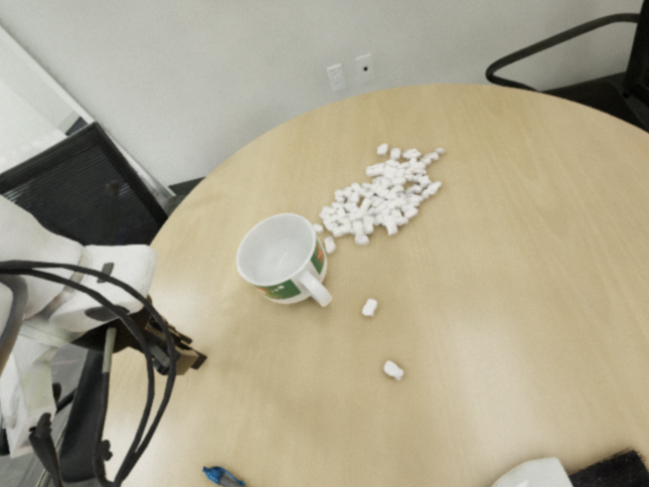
**Question:** Find the real distance, not the image one, between the spot at pixel (x=466, y=446) and the white mug at (x=283, y=257). In meters, please.
**Answer:** 0.335 meters

**Question:** Report the depth value at the white mug at (x=283, y=257). In meters, please.
**Answer:** 0.501 meters

**Question:** Of the spot at pixel (x=211, y=260) and the spot at pixel (x=252, y=457), which one is farther from the camera?
**Answer:** the spot at pixel (x=211, y=260)

**Question:** Determine whether the spot at pixel (x=225, y=460) or the spot at pixel (x=158, y=53) is closer to the camera.
**Answer:** the spot at pixel (x=225, y=460)

**Question:** Depth to the spot at pixel (x=631, y=184), please. In meters, please.
**Answer:** 0.412 meters

**Question:** What's the distance from my viewpoint to the spot at pixel (x=466, y=446)? In meters, please.
**Answer:** 0.312 meters

**Question:** How far off is the spot at pixel (x=165, y=239) from whoever took this picture? In meters, please.
**Answer:** 0.643 meters

